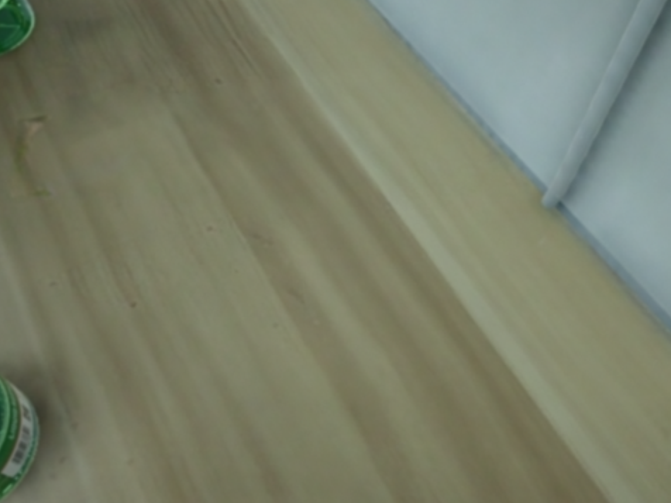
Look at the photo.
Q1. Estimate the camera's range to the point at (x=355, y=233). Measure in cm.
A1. 24.7 centimeters

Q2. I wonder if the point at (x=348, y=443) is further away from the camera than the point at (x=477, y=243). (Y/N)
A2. N

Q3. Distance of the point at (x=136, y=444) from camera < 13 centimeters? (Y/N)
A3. N

